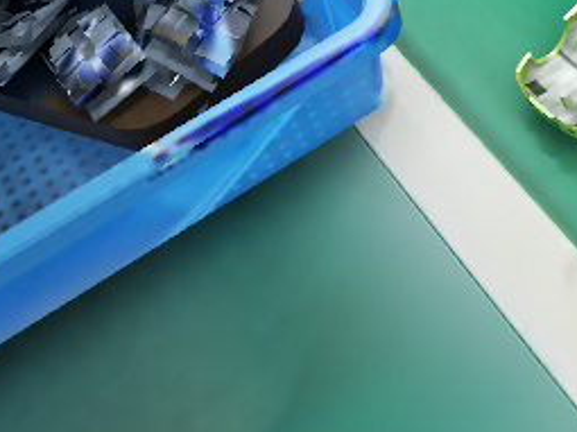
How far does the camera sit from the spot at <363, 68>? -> 450 millimetres.
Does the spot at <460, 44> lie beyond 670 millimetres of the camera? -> No.
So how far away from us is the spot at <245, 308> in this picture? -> 451 millimetres.
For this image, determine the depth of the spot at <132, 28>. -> 519 millimetres.
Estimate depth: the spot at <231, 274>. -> 462 millimetres.
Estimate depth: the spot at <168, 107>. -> 493 millimetres.
